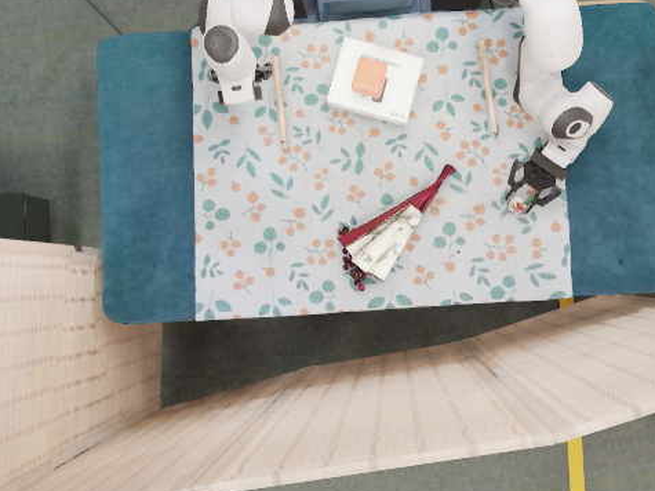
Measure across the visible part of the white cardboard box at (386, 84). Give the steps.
Actual size ≈ 20.3 cm
Endpoints: (335, 70), (415, 92)
Size in the image = √((415 - 335)² + (92 - 70)²) = 83 px
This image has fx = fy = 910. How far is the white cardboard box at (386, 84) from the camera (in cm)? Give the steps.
Depth = focal length · actual size / size in the image = 910 · 20.3 / 83 = 222.6 cm
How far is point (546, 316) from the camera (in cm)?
284.2
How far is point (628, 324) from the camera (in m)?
2.071
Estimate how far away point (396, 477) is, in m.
2.911
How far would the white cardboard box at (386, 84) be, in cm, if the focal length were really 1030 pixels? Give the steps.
Depth = focal length · actual size / size in the image = 1030 · 20.3 / 83 = 251.9 cm
